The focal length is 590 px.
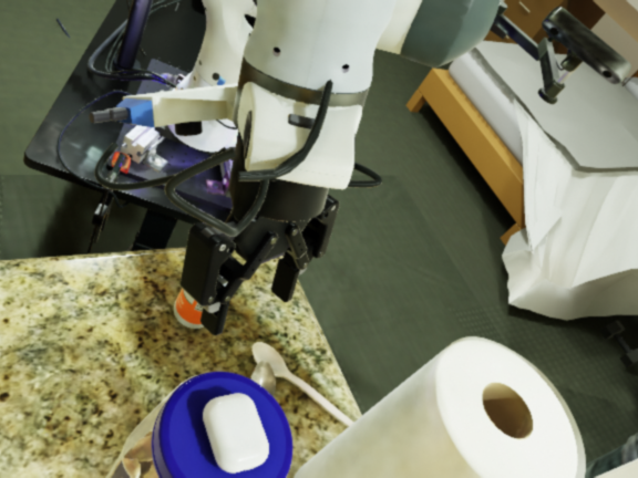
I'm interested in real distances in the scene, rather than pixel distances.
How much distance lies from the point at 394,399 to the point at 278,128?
0.896 ft

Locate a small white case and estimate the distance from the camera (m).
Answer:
(234, 426), 0.452 m

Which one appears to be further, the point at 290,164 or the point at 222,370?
the point at 222,370

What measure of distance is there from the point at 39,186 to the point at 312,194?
179.6 centimetres

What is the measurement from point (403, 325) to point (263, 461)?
190.9cm

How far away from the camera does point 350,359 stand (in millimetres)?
2091

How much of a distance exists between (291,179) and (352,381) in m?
1.772

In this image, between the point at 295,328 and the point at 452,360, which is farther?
the point at 295,328

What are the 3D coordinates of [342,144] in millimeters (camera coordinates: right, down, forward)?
(14, -57, 353)

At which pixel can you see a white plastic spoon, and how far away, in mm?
(279, 371), 735 mm

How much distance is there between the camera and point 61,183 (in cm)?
199.1

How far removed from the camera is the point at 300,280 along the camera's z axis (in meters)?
2.219

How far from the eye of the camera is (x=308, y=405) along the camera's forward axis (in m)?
0.729

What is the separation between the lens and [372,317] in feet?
7.452

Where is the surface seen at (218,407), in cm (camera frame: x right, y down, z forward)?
(-7.8, 13.2, 45.6)

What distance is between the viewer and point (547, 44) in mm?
1278

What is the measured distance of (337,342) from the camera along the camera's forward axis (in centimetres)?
211.1

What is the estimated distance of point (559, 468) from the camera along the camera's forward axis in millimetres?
460

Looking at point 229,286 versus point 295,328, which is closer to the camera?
point 229,286
